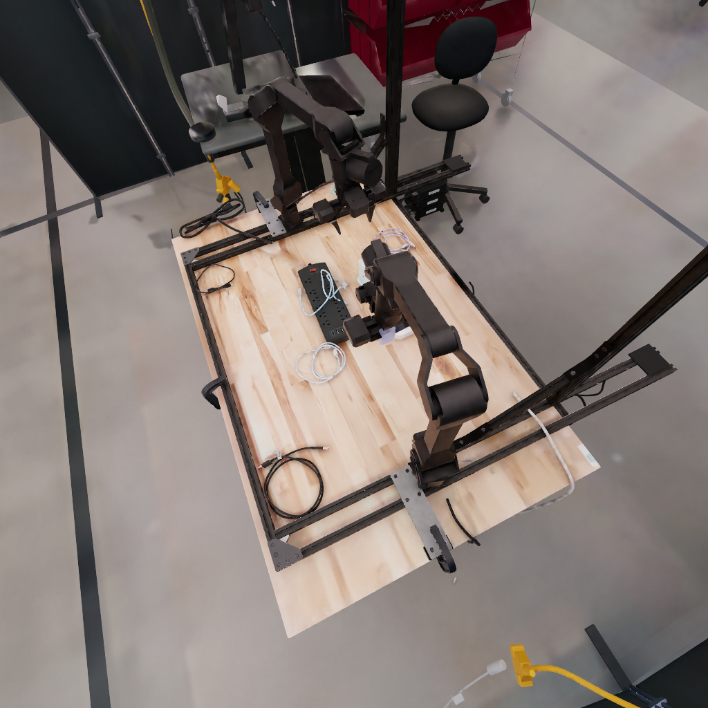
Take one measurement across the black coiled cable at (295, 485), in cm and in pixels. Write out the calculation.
Actual span: about 15.1 cm
Edges: (292, 451), (299, 517)
Apparent span = sqrt((299 - 292)^2 + (517 - 451)^2) = 66 px
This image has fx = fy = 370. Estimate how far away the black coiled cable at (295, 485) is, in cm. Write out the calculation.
Depth = focal length * actual span / apparent span = 370 * 15.1 / 66 = 84.7 cm
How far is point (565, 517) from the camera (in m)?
1.554
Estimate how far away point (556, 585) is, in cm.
144.1
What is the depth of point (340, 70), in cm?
165.6
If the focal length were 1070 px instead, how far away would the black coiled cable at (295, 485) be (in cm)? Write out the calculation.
Depth = focal length * actual span / apparent span = 1070 * 15.1 / 66 = 244.8 cm
